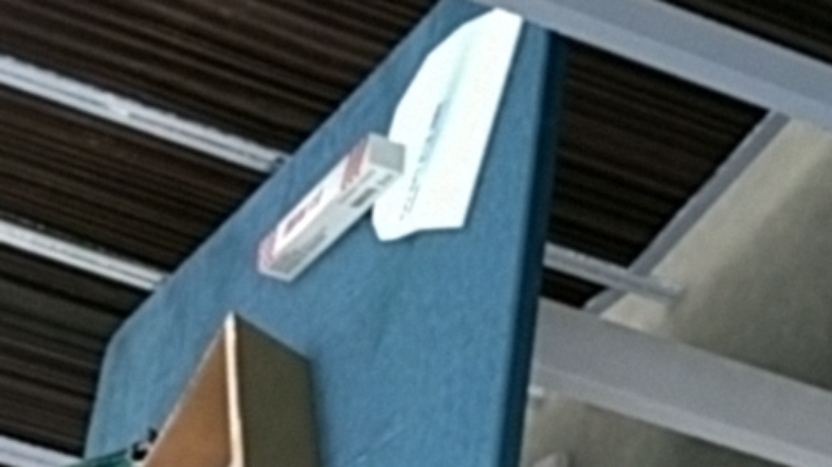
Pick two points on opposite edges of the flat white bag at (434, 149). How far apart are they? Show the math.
Actual size: about 23.6 cm
Edges: (411, 231), (473, 21)
Size in pixels = sqrt((473 - 411)^2 + (231 - 21)^2) = 219 px
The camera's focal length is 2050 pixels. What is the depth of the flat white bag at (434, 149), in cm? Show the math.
Depth = focal length * actual size / size in pixels = 2050 * 23.6 / 219 = 220.9 cm
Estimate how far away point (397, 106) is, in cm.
237.8
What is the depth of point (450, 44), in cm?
225.6
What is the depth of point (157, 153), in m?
2.973
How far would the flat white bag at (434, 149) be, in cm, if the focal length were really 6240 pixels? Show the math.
Depth = focal length * actual size / size in pixels = 6240 * 23.6 / 219 = 672.4 cm
